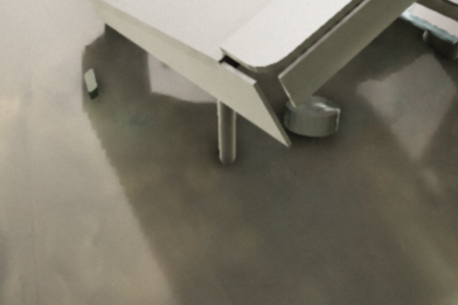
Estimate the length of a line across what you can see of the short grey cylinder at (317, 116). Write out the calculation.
True size ≈ 3.4 cm
Endpoints: (285, 113), (338, 118)
Size in the image = sqrt((338 - 285)^2 + (118 - 113)^2) = 53 px
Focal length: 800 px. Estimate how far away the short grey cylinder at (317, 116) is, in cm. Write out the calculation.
Distance from the camera = focal length * true size / size in the image = 800 * 3.4 / 53 = 51.3 cm
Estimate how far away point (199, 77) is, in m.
0.421
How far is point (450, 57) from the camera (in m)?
0.557
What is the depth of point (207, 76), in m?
0.405
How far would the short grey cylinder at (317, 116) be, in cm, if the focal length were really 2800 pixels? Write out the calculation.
Distance from the camera = focal length * true size / size in the image = 2800 * 3.4 / 53 = 179.6 cm
